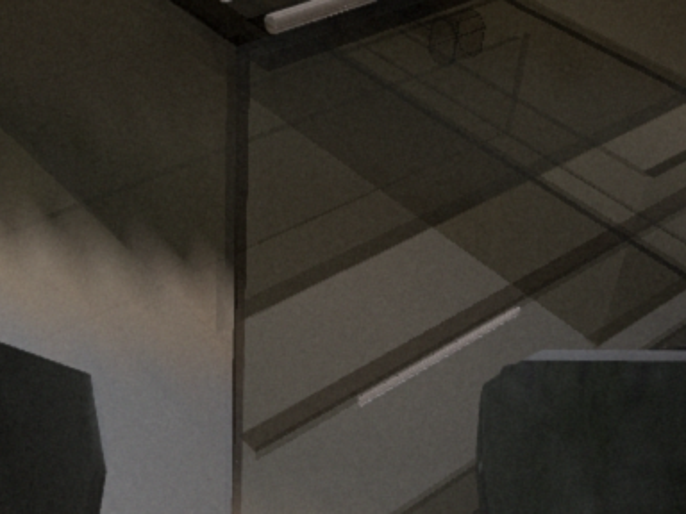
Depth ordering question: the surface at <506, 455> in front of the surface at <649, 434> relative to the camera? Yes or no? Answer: No
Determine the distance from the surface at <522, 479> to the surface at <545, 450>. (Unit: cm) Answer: 0.9
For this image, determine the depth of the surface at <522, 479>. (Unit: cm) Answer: 7.5
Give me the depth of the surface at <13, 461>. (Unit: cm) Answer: 7.1
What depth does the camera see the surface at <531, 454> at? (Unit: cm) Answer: 7.1
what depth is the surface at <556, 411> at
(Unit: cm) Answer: 6.3
